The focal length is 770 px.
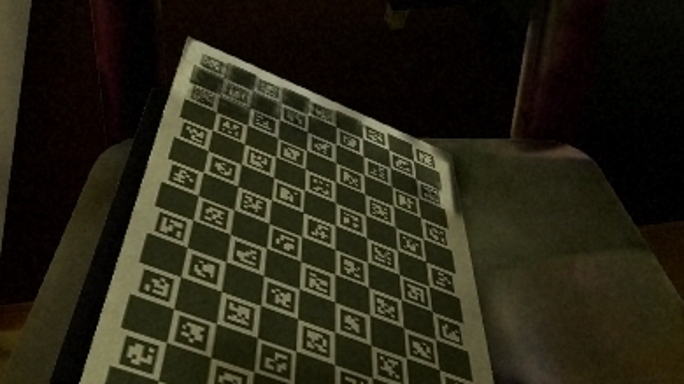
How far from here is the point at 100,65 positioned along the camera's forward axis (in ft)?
1.689

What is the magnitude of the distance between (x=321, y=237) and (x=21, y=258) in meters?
0.841

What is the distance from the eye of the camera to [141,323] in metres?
0.297

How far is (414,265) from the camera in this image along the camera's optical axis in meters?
0.415

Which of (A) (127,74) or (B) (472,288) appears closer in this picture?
(B) (472,288)

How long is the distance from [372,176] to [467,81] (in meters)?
1.146

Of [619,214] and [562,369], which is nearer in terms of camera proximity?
[562,369]

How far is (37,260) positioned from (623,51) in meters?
0.938

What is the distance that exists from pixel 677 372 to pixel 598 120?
732 mm

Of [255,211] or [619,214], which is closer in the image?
[255,211]

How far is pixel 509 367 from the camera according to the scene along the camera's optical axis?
0.389m

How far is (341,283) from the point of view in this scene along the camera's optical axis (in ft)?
1.229

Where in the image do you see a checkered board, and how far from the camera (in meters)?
[251, 206], 0.384 meters

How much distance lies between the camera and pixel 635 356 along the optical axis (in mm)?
400

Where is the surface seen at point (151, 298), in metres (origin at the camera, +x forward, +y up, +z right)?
(0.309, -0.044, -0.078)

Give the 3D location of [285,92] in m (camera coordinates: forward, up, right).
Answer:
(0.481, 0.061, -0.036)

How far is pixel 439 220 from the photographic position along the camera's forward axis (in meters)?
0.461

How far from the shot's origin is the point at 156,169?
0.369 metres
